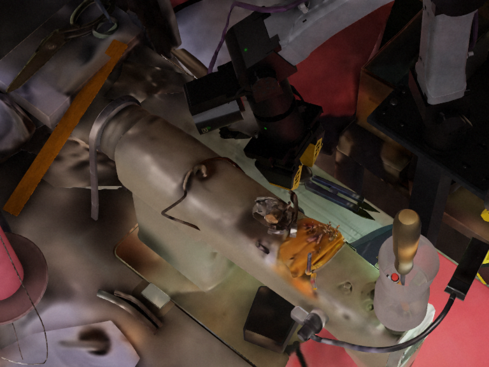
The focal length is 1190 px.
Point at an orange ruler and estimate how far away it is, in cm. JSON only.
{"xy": [11, 204], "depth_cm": 167.5}
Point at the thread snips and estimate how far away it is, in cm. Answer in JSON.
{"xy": [349, 206], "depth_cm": 158.6}
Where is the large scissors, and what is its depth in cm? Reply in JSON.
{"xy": [49, 48], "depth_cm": 176.5}
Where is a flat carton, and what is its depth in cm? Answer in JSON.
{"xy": [69, 81], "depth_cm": 174.2}
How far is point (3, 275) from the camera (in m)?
1.223
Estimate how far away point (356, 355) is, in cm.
139.4
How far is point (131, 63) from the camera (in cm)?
179.2
